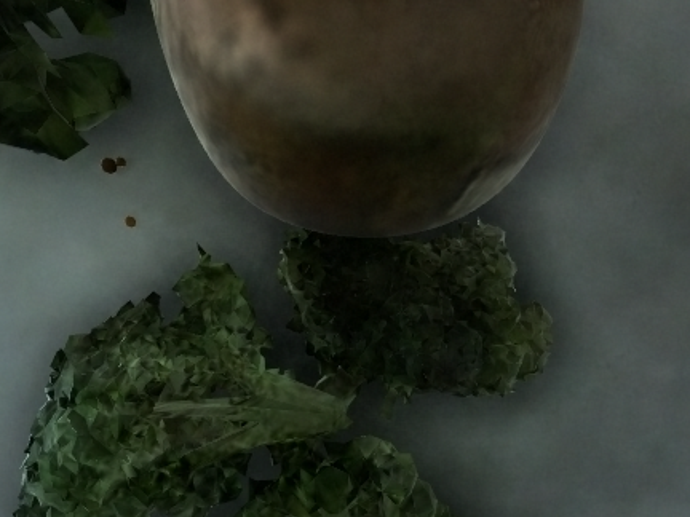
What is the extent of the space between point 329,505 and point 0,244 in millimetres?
79

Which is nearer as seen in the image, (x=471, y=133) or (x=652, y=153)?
(x=471, y=133)

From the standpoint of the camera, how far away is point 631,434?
95 millimetres

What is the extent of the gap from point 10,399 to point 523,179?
109 mm

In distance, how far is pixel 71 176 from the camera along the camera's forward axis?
0.302 ft

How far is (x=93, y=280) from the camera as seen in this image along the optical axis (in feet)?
0.303

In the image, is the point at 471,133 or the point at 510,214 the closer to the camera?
the point at 471,133

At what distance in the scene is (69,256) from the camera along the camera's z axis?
92mm

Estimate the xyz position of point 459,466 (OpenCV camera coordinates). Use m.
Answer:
(0.022, 0.040, 0.094)

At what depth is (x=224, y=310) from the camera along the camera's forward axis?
8.0 cm

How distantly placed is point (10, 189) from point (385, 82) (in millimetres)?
83

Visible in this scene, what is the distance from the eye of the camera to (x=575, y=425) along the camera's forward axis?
0.312ft

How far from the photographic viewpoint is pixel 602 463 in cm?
9.5

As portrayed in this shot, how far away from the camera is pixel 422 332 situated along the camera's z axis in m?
0.072

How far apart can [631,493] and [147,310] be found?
0.315 feet

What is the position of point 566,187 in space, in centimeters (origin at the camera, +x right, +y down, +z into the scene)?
(4.3, -1.4, 9.5)

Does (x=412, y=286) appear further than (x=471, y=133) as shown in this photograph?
Yes
